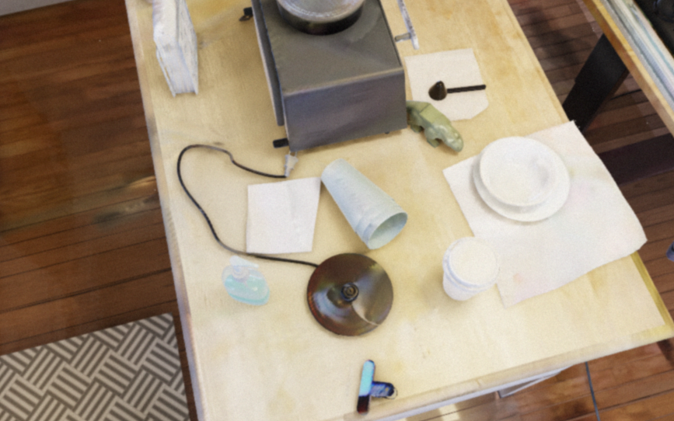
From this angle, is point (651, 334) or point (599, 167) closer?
point (651, 334)

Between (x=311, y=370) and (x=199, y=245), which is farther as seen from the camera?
(x=199, y=245)

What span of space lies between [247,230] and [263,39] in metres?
0.337

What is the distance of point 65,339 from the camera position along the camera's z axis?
1907 mm

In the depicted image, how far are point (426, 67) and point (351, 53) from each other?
28.7 centimetres

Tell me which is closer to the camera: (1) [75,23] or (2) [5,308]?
(2) [5,308]

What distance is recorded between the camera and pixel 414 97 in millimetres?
1207

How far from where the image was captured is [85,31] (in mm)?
2435

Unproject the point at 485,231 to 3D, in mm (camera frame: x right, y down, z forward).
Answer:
(265, 37, 1087)

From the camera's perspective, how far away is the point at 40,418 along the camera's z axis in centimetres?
179.7

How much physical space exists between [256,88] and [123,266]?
1062 millimetres

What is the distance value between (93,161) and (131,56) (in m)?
0.487

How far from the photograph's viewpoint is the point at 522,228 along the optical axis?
1.090 meters

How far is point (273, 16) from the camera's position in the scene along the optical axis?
1.032 m

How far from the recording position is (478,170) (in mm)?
1116

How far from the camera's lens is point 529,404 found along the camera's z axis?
1836 mm

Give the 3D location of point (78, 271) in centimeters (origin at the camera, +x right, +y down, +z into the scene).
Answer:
(-87.1, 20.6, 200.3)
